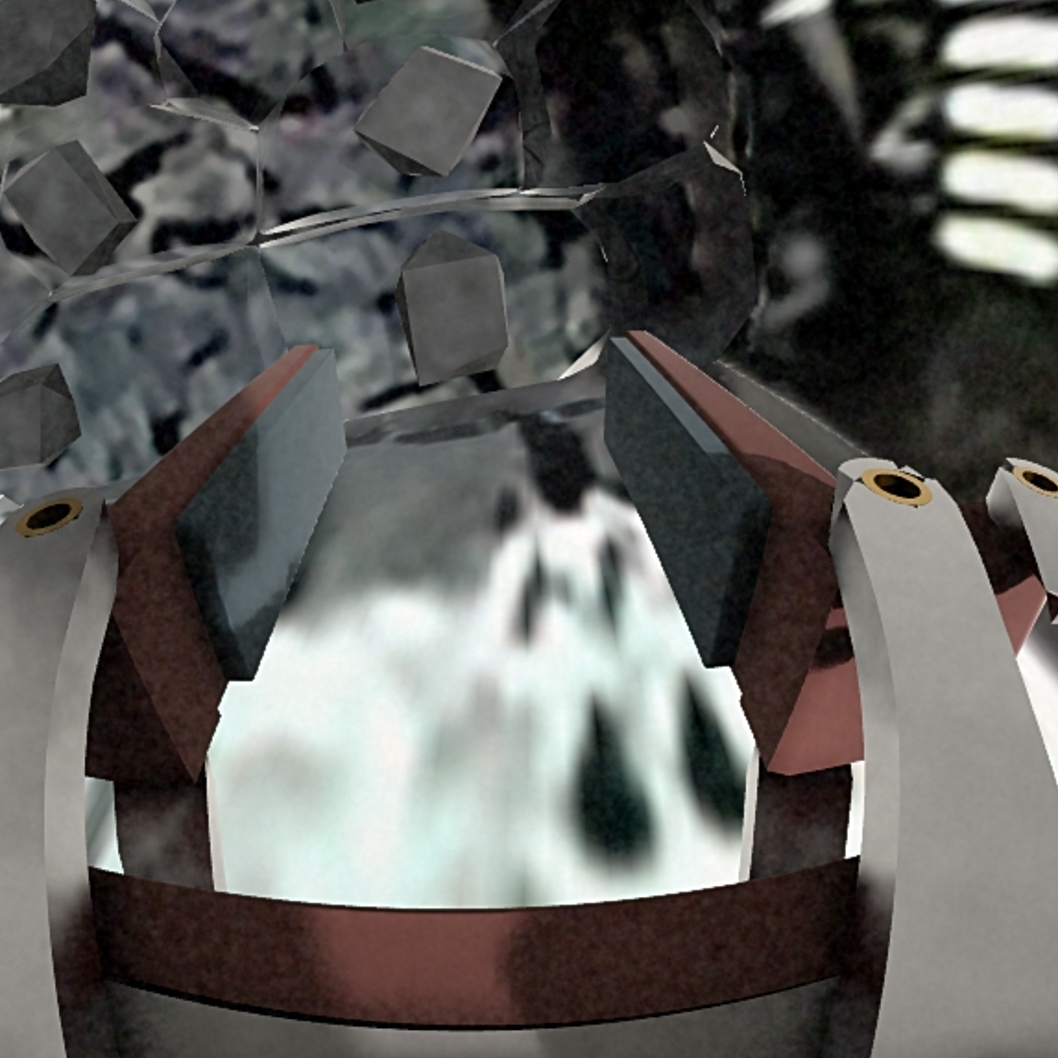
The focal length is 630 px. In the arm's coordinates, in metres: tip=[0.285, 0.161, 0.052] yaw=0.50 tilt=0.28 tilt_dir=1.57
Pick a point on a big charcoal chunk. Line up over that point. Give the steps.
Big charcoal chunk: pixel (569, 67)
Spot straight below the gripper: (446, 377)
Error right in the picture: about 0.039 m
Error up in the picture: about 0.087 m
Picture right, in the arm's axes = (cos(yaw), sin(yaw)) = (cos(0.50), sin(0.50)) = (0.878, 0.479)
Picture up, in the arm's axes = (-sin(yaw), cos(yaw)) = (-0.479, 0.878)
Move = error right * picture right + error up * picture up = 0.039 * (0.878, 0.479) + 0.087 * (-0.479, 0.878) = (-0.007, 0.095) m
New position = tip + move = (0.285, 0.161) + (-0.007, 0.095) = (0.278, 0.256) m
Distance to move = sqrt((-0.007)^2 + 0.095^2) = 0.095 m
Lined up to begin with (within 0.02 m)? 0.095 >= 0.02, so no
